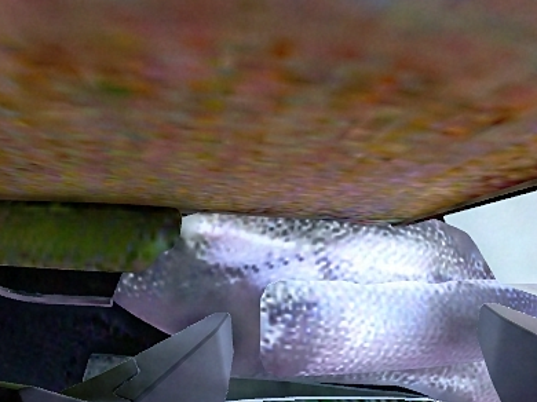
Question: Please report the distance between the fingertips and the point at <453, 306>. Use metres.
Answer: 0.029 m

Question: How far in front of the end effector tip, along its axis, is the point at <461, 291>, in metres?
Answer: 0.012 m

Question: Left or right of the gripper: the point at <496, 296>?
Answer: right

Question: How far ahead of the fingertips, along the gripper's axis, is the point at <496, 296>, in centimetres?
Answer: 1.3 cm

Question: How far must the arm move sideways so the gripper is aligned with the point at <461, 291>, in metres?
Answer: 0.032 m to the right

